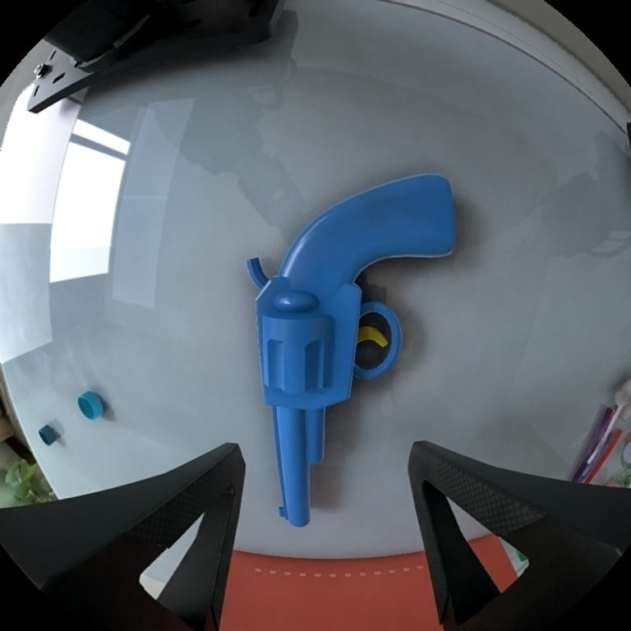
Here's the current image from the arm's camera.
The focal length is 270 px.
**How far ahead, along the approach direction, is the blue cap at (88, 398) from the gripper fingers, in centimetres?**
4.9

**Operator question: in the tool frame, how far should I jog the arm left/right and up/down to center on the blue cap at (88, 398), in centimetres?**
left: 16.1, down: 1.7

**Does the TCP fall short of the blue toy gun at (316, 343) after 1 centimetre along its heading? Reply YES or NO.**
YES

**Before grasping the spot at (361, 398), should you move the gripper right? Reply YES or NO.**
YES

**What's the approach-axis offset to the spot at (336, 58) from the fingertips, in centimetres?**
4.2

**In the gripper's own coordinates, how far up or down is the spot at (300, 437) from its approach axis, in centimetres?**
down: 1.2

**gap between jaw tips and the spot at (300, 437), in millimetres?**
36

